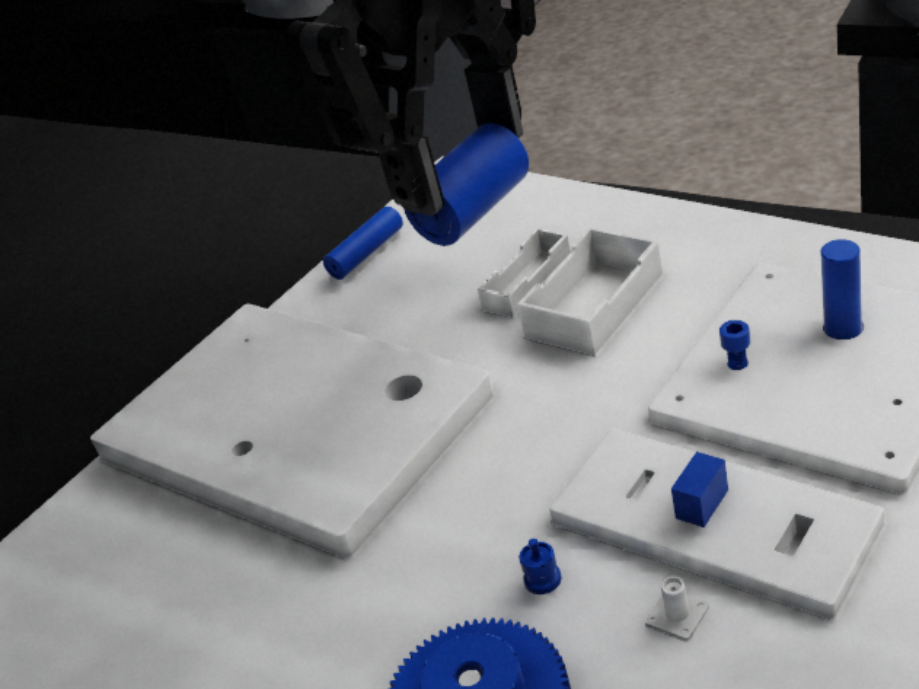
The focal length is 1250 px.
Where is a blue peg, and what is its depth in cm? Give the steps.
Location: (835, 271)
Edge pixels: (840, 239), (842, 339)
Size in the image = sqrt((842 - 840)^2 + (339 - 239)^2) = 100 px
Actual size: about 4.4 cm
Depth = focal length * actual size / size in the image = 1250 * 4.4 / 100 = 55.0 cm
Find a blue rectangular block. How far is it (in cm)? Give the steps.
Location: (693, 484)
Edge pixels: (680, 519), (719, 458)
Size in the image = sqrt((719 - 680)^2 + (519 - 458)^2) = 72 px
Actual size: about 2.7 cm
Depth = focal length * actual size / size in the image = 1250 * 2.7 / 72 = 46.9 cm
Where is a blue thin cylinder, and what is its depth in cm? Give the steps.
Location: (351, 257)
Edge pixels: (327, 272), (397, 212)
Size in the image = sqrt((397 - 327)^2 + (272 - 212)^2) = 92 px
Actual size: about 5.1 cm
Depth = focal length * actual size / size in the image = 1250 * 5.1 / 92 = 69.3 cm
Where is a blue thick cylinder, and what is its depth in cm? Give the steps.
Location: (500, 163)
Edge pixels: (416, 230), (516, 136)
Size in the image = sqrt((516 - 416)^2 + (230 - 136)^2) = 137 px
Actual size: about 6.6 cm
Depth = focal length * actual size / size in the image = 1250 * 6.6 / 137 = 60.2 cm
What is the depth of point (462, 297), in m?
0.62
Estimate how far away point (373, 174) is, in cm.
74.6
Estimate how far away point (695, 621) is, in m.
0.44
